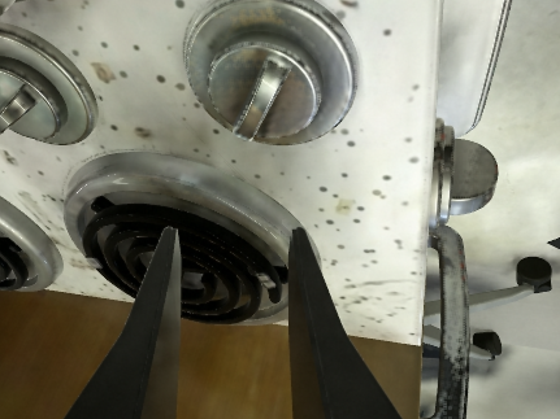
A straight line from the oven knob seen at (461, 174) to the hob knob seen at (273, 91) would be 133 mm long.
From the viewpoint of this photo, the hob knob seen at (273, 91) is 121 mm away.
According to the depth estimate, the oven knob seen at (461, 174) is 222 mm from the camera.
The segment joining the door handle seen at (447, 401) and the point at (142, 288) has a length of 249 mm.
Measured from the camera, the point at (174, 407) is 106 mm away.
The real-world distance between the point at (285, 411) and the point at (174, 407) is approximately 160 mm.
